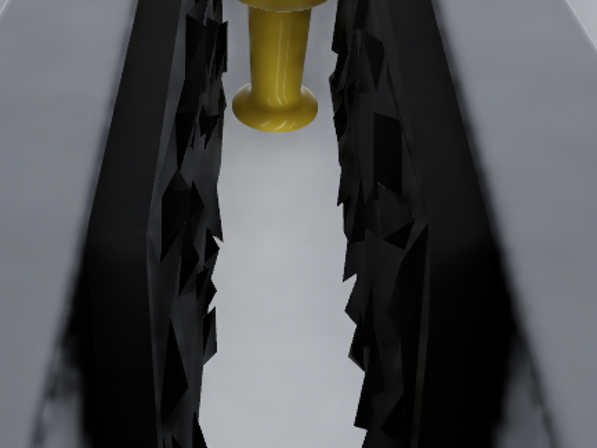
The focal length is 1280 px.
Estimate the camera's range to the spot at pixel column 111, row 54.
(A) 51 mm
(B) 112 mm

(A)

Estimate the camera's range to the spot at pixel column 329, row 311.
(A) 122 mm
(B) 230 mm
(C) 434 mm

(A)

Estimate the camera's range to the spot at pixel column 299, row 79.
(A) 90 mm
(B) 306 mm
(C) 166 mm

(A)

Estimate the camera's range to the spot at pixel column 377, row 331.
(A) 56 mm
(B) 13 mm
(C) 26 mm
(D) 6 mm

(A)

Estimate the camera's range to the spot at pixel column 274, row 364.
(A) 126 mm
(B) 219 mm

(A)

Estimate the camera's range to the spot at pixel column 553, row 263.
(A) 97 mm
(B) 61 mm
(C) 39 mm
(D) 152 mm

(C)

